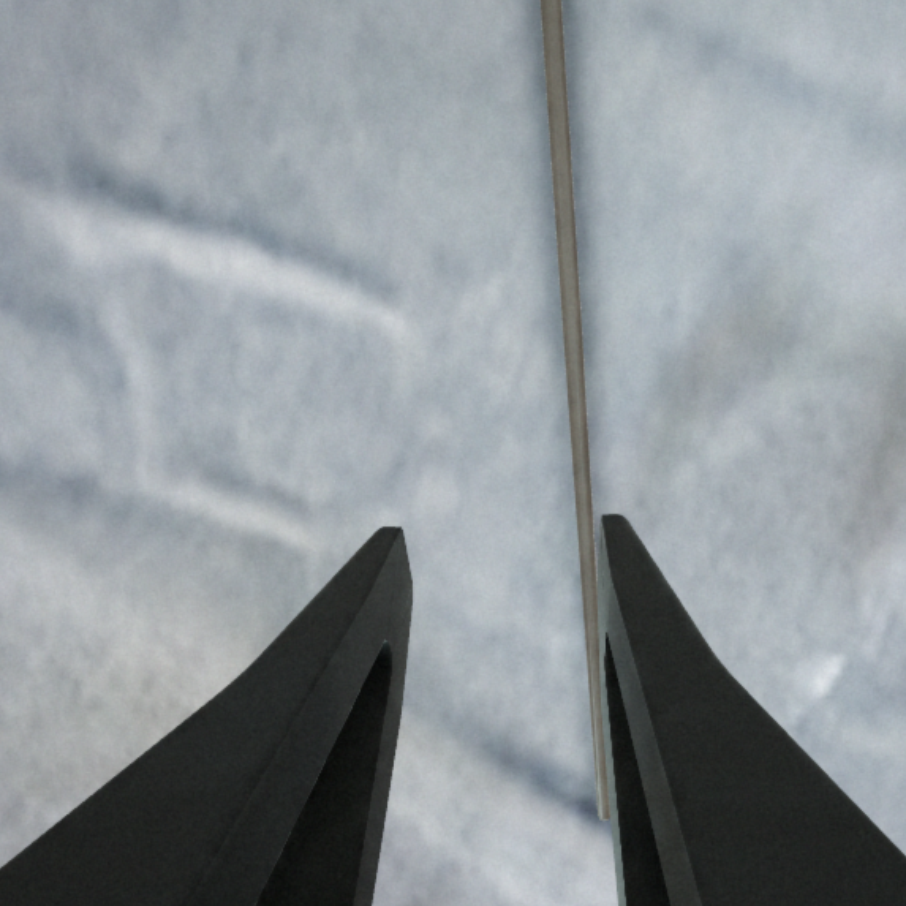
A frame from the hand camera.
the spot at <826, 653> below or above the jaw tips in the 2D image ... below
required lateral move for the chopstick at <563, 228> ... right
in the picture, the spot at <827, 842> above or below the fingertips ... below
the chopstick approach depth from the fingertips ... 118 mm
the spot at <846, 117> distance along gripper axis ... 136 mm
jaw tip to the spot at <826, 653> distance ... 152 mm
